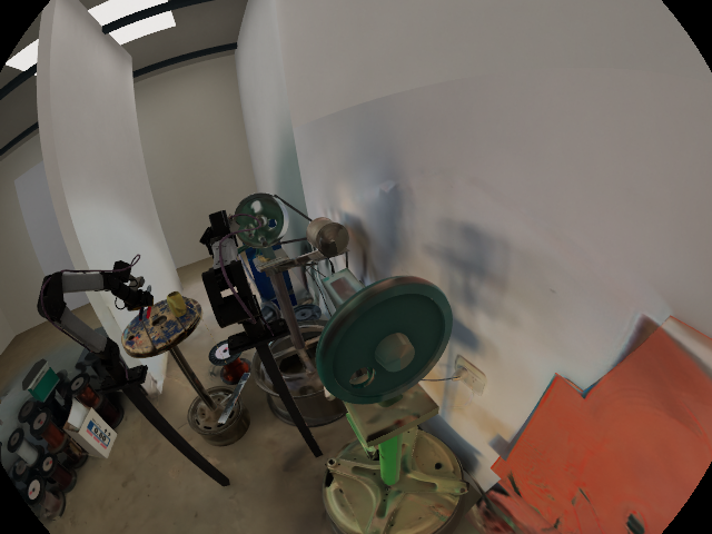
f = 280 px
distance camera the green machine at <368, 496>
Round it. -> approx. 76 centimetres
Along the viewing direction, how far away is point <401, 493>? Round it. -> approx. 74 centimetres
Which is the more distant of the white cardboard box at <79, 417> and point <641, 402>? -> the white cardboard box at <79, 417>
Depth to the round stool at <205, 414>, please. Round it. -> approx. 133 centimetres
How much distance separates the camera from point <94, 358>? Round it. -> approx. 139 centimetres
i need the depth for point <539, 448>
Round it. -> approx. 52 centimetres
